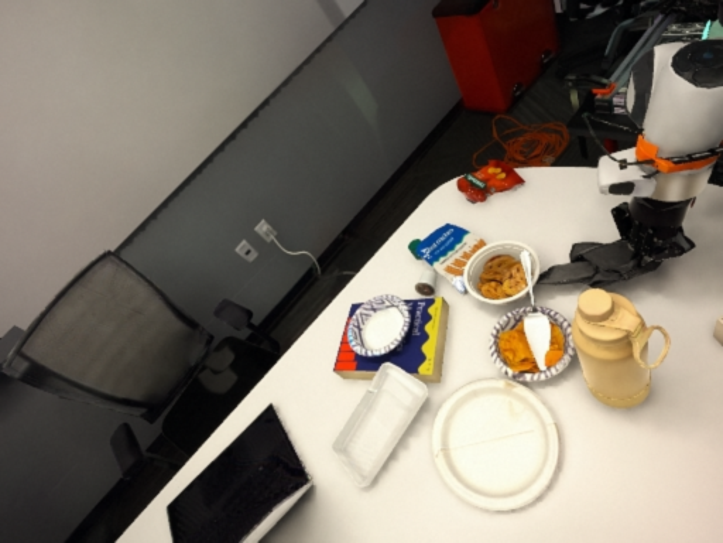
<question>Tell me which of the tan water bottle at (613, 371) and the black cloth at (600, 258) sits nearer to the lens.</question>
<answer>tan water bottle</answer>
<question>Looking at this photo, what's the depth of the chair at (92, 335)? (in inches)</question>
<answer>59.4</answer>
<question>Which is closer to the camera if you compare the patterned paper bowl at (394, 320) and the white plate at (506, 436)?</question>
<answer>white plate</answer>
<question>please estimate depth for the translucent plastic tray at (362, 430)
(in inches)</question>
<answer>34.0</answer>
<question>How far away does the laptop at (266, 485) sit from the point where this was shot? (in inches)</question>
<answer>35.8</answer>
<question>Please determine whether the spot at pixel (311, 530) is closer to the camera than the spot at pixel (105, 95).</question>
<answer>yes</answer>
